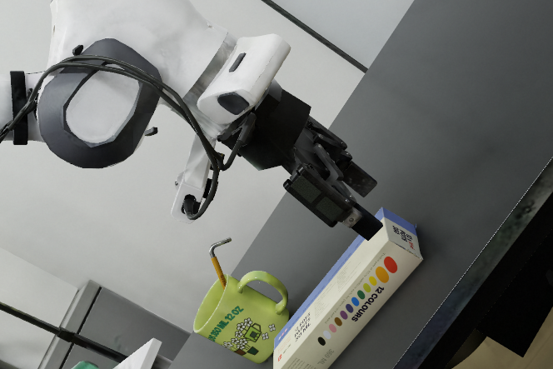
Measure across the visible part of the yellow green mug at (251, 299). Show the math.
Actual size ≈ 11.2 cm
Edges: (227, 348), (265, 271)
Size in pixels = √((265 − 227)² + (348 − 271)²) = 86 px
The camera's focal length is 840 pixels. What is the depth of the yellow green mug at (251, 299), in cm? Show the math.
Distance = focal length × actual size / size in pixels = 840 × 11.2 / 86 = 109.4 cm
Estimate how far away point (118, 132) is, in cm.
70.1
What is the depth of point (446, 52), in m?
1.075
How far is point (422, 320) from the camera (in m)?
0.773
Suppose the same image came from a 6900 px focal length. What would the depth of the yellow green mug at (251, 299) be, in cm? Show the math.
Distance = focal length × actual size / size in pixels = 6900 × 11.2 / 86 = 898.6 cm
